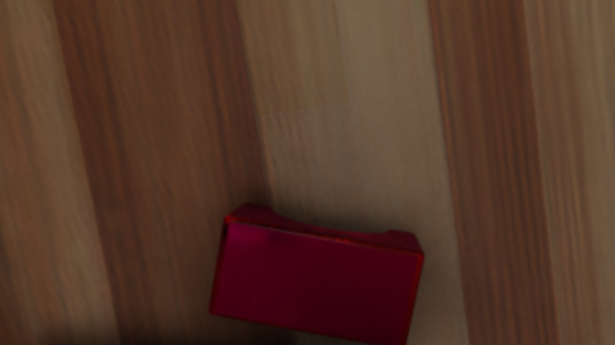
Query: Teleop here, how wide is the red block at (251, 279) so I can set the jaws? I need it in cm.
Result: 3.1 cm
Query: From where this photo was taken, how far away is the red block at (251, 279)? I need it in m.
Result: 0.169 m
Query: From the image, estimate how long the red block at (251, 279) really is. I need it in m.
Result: 0.059 m
